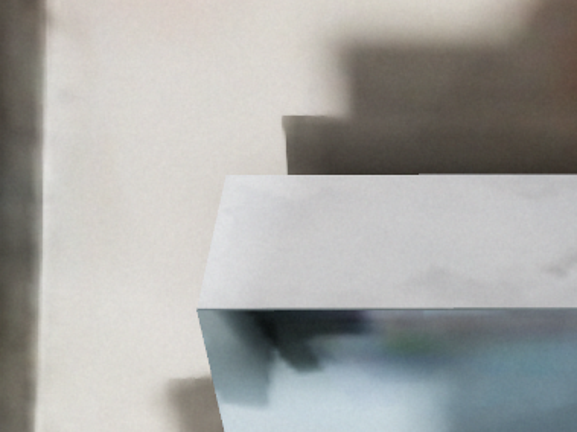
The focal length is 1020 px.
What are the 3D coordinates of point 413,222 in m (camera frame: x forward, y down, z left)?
(0.101, 0.001, -0.013)

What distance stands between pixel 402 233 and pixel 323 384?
0.02 m

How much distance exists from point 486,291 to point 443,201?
0.01 metres

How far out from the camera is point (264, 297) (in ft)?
0.32

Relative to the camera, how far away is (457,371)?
0.324 feet

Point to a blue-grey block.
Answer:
(494, 393)

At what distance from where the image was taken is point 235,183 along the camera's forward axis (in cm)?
10.8

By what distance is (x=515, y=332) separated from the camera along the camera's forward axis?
0.308 ft

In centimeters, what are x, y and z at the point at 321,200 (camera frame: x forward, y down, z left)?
(10.5, -0.2, -0.4)

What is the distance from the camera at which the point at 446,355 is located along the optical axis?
9.7 centimetres

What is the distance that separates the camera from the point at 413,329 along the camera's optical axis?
95mm

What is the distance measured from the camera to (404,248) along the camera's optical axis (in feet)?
0.32

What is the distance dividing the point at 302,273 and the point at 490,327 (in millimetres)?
19

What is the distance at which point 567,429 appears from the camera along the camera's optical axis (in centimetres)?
10.4
